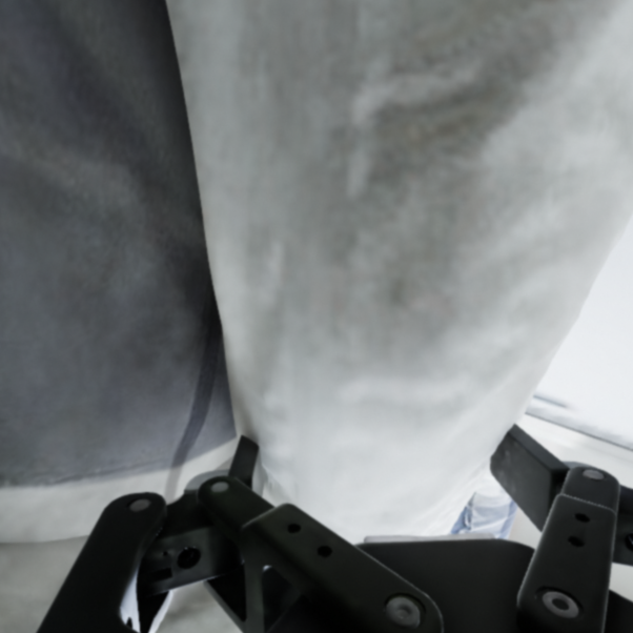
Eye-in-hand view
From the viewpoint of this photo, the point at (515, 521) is 1.584 m away.
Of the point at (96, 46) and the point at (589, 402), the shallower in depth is the point at (96, 46).
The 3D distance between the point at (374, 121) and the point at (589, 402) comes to 1.827 m.
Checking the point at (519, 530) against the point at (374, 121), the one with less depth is the point at (374, 121).
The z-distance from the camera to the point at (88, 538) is 0.088 m.
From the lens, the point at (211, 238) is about 0.090 m away.
